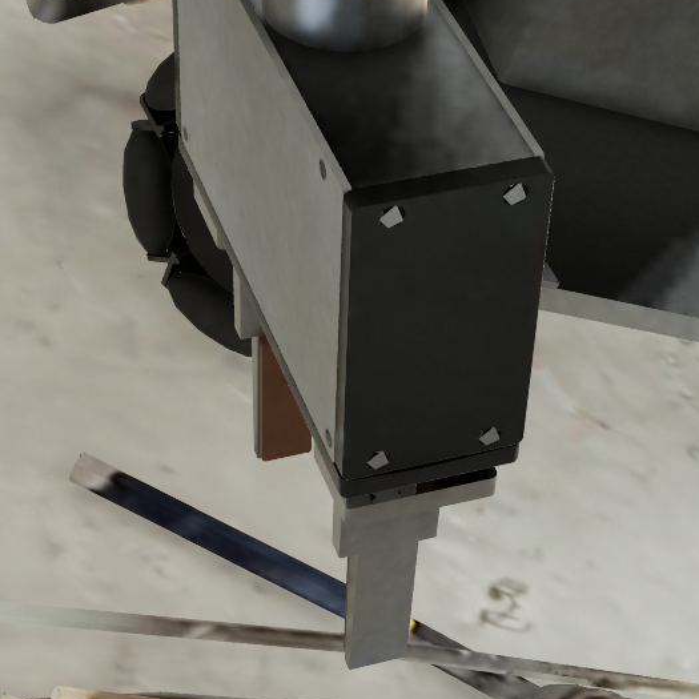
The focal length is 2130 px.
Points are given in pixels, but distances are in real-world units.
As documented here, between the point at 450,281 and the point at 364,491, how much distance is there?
6.0 cm

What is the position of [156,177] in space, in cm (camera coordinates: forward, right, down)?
(84.9, -7.7, -6.8)

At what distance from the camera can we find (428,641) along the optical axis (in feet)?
2.479

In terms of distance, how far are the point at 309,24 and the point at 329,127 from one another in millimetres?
31

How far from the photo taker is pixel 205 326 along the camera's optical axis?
85.4 centimetres

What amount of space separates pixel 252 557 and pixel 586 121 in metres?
0.235

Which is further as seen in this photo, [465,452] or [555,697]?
[555,697]

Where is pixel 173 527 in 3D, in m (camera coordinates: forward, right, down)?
(0.764, -0.063, 0.064)

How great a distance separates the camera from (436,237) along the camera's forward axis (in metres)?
0.437

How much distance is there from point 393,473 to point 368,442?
0.013 metres

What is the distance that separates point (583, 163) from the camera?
833 millimetres

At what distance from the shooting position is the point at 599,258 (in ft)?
2.543

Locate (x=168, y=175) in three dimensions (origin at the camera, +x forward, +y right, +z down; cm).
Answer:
(85.3, -7.2, -6.9)

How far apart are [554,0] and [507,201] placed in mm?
424

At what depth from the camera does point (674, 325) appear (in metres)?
0.767

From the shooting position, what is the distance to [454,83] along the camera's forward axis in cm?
45.9

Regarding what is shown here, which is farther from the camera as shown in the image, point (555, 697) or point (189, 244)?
point (189, 244)

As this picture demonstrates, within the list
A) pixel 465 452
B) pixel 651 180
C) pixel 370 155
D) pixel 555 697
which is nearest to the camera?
pixel 370 155

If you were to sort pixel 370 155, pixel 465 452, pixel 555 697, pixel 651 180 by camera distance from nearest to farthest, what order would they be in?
pixel 370 155 < pixel 465 452 < pixel 555 697 < pixel 651 180

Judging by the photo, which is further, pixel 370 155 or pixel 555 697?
pixel 555 697

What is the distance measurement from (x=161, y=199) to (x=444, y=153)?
424mm

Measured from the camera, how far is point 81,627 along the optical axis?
26.91 inches

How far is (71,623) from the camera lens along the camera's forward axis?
68.1cm
